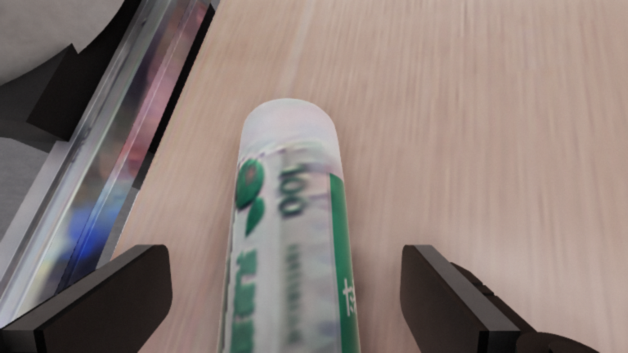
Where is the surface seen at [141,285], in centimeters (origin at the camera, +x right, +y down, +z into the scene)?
(-4.3, 2.7, 6.9)

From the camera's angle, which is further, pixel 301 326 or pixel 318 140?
pixel 318 140

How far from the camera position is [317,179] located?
0.08 metres

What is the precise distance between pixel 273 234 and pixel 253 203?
12mm

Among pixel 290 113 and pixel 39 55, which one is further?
pixel 39 55

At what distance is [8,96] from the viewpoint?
0.454 ft

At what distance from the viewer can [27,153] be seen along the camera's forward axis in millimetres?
1115

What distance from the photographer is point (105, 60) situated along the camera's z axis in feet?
0.54

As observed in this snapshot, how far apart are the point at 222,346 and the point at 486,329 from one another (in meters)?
0.06

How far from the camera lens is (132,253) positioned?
0.07 metres

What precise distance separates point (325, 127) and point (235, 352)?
69 mm

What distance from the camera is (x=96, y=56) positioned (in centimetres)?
15.8

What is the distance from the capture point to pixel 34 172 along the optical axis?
1073mm

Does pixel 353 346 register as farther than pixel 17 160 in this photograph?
No

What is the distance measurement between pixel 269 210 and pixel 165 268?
35mm

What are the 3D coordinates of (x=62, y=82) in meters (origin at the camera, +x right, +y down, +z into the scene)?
(-0.130, -0.048, 0.143)

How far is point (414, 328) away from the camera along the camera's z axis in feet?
0.23

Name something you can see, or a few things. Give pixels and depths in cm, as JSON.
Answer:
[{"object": "small white bottle", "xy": [307, 303], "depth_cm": 6.9}]
